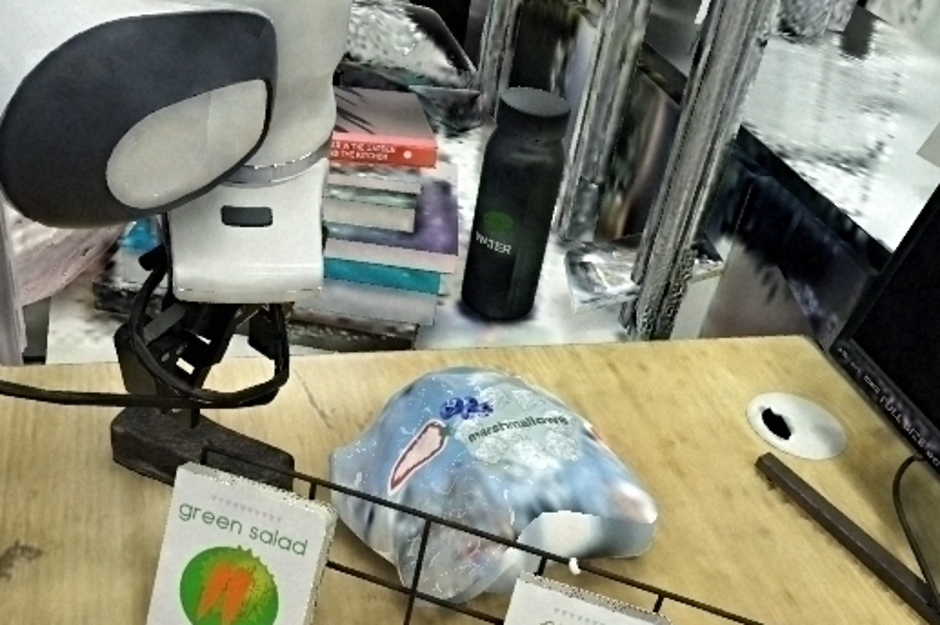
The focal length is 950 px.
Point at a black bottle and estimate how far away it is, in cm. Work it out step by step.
Pixel: (495, 287)
Edge pixels: (492, 319), (538, 89)
Span in pixels = √((538 − 492)² + (319 − 89)²) = 235 px
Real span ≈ 23.4 cm
Distance from the camera = focal length × real span / span in pixels = 950 × 23.4 / 235 = 94.6 cm
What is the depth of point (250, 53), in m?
0.341
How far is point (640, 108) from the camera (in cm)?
159.9
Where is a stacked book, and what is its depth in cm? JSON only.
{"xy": [353, 171], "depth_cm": 90.6}
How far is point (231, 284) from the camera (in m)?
0.410
